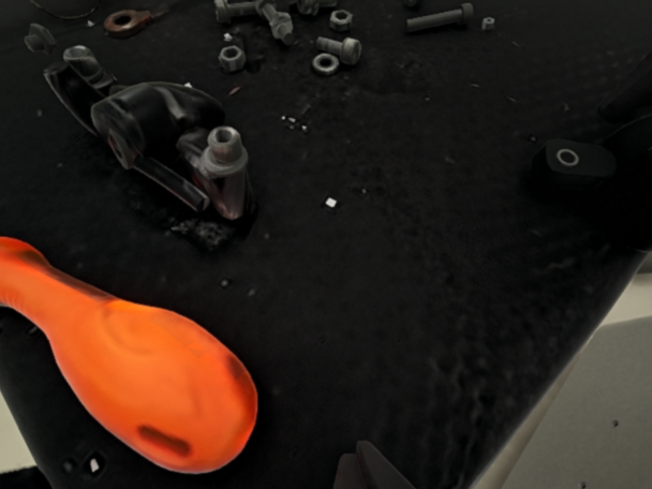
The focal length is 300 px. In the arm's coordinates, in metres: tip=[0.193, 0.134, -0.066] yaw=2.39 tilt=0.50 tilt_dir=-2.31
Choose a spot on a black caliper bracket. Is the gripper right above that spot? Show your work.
Black caliper bracket: pixel (145, 110)
Spot straight below the gripper: (349, 456)
Offset right in the image: about -0.062 m
Offset up in the image: about 0.097 m
Image right, in the arm's axes = (cos(yaw), sin(yaw)) = (cos(2.39), sin(2.39)) = (-0.731, 0.683)
Image up, in the arm's axes = (-sin(yaw), cos(yaw)) = (-0.683, -0.731)
Move = offset right * image right + offset up * image up = -0.062 * (-0.731, 0.683) + 0.097 * (-0.683, -0.731) = (-0.021, -0.113) m
New position = tip + move = (0.193, 0.134) + (-0.021, -0.113) = (0.172, 0.021) m
Distance to move = sqrt((-0.021)^2 + (-0.113)^2) = 0.115 m
Lined up (within 0.02 m)? 0.115 >= 0.02, so no
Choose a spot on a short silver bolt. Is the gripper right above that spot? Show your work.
Short silver bolt: pixel (351, 47)
Spot straight below the gripper: (349, 456)
Offset right in the image: about 0.007 m
Offset up in the image: about 0.160 m
Image right, in the arm's axes = (cos(yaw), sin(yaw)) = (cos(2.39), sin(2.39)) = (-0.731, 0.683)
Image up, in the arm's axes = (-sin(yaw), cos(yaw)) = (-0.683, -0.731)
Move = offset right * image right + offset up * image up = 0.007 * (-0.731, 0.683) + 0.160 * (-0.683, -0.731) = (-0.114, -0.112) m
New position = tip + move = (0.193, 0.134) + (-0.114, -0.112) = (0.079, 0.022) m
Distance to move = sqrt((-0.114)^2 + (-0.112)^2) = 0.160 m
Lined up (within 0.02 m)? 0.160 >= 0.02, so no
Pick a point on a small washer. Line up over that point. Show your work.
Small washer: pixel (316, 63)
Spot straight below the gripper: (349, 456)
Offset right in the image: about -0.009 m
Offset up in the image: about 0.159 m
Image right, in the arm's axes = (cos(yaw), sin(yaw)) = (cos(2.39), sin(2.39)) = (-0.731, 0.683)
Image up, in the arm's axes = (-sin(yaw), cos(yaw)) = (-0.683, -0.731)
Move = offset right * image right + offset up * image up = -0.009 * (-0.731, 0.683) + 0.159 * (-0.683, -0.731) = (-0.102, -0.122) m
New position = tip + move = (0.193, 0.134) + (-0.102, -0.122) = (0.091, 0.012) m
Distance to move = sqrt((-0.102)^2 + (-0.122)^2) = 0.159 m
Lined up to begin with (within 0.02 m)? 0.159 >= 0.02, so no
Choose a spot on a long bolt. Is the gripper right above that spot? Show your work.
Long bolt: pixel (459, 14)
Spot straight below the gripper: (349, 456)
Offset right in the image: about 0.062 m
Offset up in the image: about 0.188 m
Image right, in the arm's axes = (cos(yaw), sin(yaw)) = (cos(2.39), sin(2.39)) = (-0.731, 0.683)
Image up, in the arm's axes = (-sin(yaw), cos(yaw)) = (-0.683, -0.731)
Move = offset right * image right + offset up * image up = 0.062 * (-0.731, 0.683) + 0.188 * (-0.683, -0.731) = (-0.174, -0.095) m
New position = tip + move = (0.193, 0.134) + (-0.174, -0.095) = (0.019, 0.039) m
Distance to move = sqrt((-0.174)^2 + (-0.095)^2) = 0.198 m
Lined up (within 0.02 m)? 0.198 >= 0.02, so no
